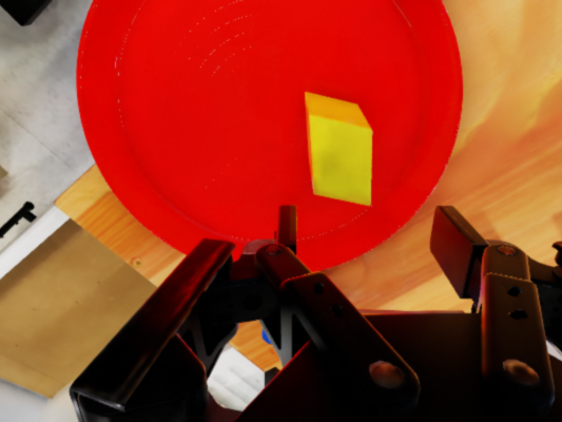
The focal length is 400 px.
Input: Give the 3D distance separating the surface at (22, 318) and the yellow block at pixel (334, 150).
Output: 40.4 centimeters
Input: farther from camera: the surface at (22, 318) than the yellow block at pixel (334, 150)? True or false?
Output: true
Input: Next, the distance between the surface at (168, 146) and the surface at (85, 93).
Output: 4.7 centimeters
Input: In this picture, how far from the camera is the surface at (168, 146)?
Output: 21.8 centimeters
